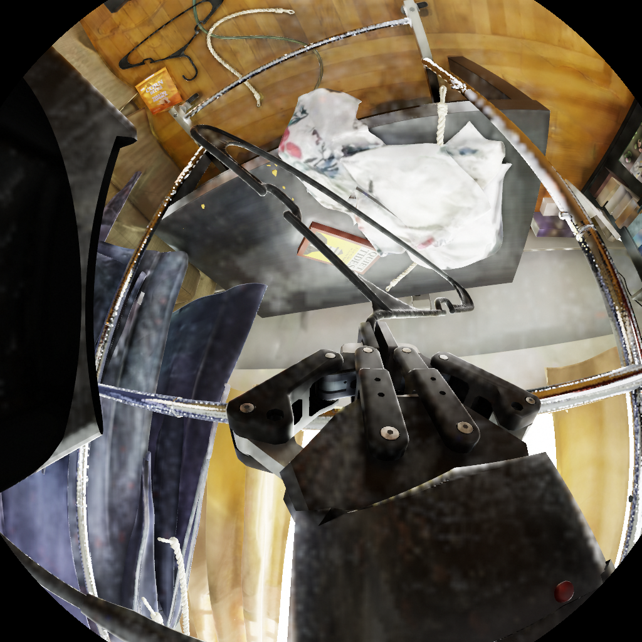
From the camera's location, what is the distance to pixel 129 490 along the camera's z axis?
0.369 metres

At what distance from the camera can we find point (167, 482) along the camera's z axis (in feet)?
1.456

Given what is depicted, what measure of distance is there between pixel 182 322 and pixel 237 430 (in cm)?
64.4

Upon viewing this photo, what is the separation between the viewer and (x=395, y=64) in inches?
19.12

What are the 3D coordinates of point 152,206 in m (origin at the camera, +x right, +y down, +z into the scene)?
(-0.564, -0.383, 0.709)

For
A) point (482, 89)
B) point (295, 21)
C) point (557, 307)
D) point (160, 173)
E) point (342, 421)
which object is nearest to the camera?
point (342, 421)

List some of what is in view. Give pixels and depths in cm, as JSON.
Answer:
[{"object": "black hanger", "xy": [206, 137], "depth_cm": 18.1}, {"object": "metal clothes rack", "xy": [568, 400], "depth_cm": 10.3}, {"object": "white cord", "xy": [183, 580], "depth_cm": 24.5}, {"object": "orange snack packet", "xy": [156, 96], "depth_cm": 52.4}, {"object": "rope", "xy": [219, 59], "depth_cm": 46.2}]

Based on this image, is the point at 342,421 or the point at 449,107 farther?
the point at 449,107

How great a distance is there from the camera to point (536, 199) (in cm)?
39.2

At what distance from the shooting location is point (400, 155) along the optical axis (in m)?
0.349

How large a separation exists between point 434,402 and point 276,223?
1.814ft

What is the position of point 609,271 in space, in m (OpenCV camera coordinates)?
(0.218, -0.037, 0.113)

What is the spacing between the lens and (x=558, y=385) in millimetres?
111

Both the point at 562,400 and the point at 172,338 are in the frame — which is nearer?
the point at 562,400

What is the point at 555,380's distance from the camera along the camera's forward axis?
61.8 centimetres

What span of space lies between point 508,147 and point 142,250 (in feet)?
2.477

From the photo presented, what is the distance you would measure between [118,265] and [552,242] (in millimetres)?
1602

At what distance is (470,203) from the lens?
1.209 feet
